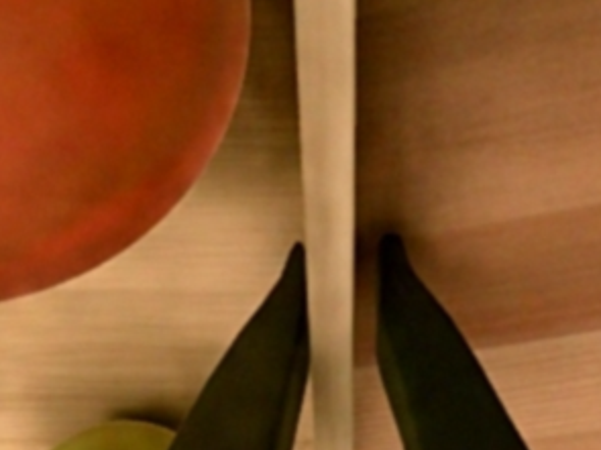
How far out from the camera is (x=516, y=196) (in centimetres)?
13.9

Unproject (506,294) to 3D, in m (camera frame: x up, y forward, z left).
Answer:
(-0.018, 0.159, -0.056)

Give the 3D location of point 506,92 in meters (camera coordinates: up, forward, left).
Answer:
(0.029, 0.123, -0.045)

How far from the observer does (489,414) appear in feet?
0.339

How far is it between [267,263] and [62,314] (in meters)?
0.059

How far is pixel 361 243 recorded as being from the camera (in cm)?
15.1

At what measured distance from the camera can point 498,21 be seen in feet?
0.373

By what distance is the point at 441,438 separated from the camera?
10.0 cm

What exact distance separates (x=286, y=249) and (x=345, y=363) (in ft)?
0.120

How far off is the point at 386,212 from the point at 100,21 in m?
0.098

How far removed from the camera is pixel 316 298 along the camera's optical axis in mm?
113

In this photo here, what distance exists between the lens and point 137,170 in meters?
0.070

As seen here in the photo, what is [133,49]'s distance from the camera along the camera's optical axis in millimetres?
62

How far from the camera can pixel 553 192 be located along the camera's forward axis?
138mm

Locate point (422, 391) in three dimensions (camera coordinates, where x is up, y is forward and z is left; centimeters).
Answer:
(-2.9, 10.8, -2.2)

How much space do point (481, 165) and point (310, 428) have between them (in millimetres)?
102
